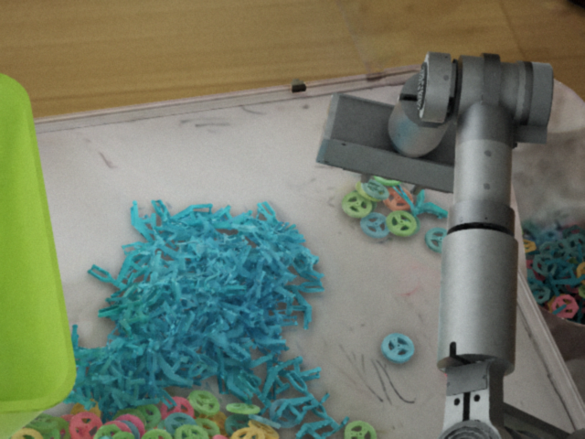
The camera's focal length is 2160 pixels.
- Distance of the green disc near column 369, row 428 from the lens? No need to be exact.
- 2.0 metres
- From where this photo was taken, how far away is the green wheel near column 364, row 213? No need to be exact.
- 2.1 metres
